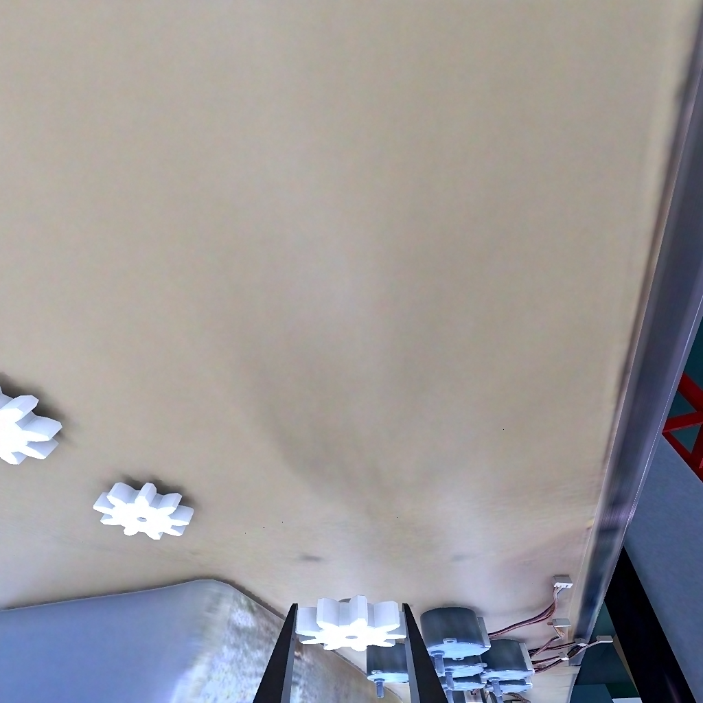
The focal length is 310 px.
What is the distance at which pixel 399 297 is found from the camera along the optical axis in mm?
71

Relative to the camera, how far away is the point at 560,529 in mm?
136

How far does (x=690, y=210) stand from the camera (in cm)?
6.1

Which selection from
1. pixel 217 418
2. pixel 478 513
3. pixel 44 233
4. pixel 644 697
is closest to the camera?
pixel 44 233

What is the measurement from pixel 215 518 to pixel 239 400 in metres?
0.073

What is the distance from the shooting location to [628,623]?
38.8 cm

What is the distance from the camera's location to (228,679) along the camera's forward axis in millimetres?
152

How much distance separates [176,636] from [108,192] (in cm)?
19.2

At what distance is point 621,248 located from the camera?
0.065m

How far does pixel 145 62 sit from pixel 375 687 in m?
0.484

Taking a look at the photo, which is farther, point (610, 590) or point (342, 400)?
point (610, 590)

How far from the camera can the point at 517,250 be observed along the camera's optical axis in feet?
0.214

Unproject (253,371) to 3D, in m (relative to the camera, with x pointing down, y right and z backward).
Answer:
(0.005, -0.027, -0.084)

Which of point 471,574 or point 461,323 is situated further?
point 471,574

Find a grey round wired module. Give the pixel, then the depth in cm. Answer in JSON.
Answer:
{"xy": [458, 635], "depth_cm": 18.1}

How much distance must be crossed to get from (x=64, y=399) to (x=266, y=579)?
14.1cm

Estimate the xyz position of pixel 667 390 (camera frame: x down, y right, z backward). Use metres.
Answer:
(0.011, 0.092, -0.089)

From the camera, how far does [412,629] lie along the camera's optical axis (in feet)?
0.283
